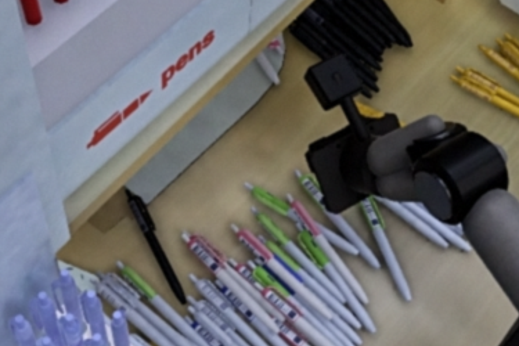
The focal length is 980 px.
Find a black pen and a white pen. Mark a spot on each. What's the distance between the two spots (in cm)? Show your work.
Black pen: at (370, 72), depth ≈ 116.0 cm
White pen: at (312, 230), depth ≈ 103.4 cm
Offset in the image plane ≈ 19.1 cm
Depth offset = 116.0 - 103.4 = 12.6 cm
Distance = √(offset in the image plane² + depth offset²) = √(19.1² + 12.6²) = 22.9 cm
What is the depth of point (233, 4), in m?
0.716
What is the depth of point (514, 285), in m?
0.776
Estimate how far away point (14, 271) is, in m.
0.618
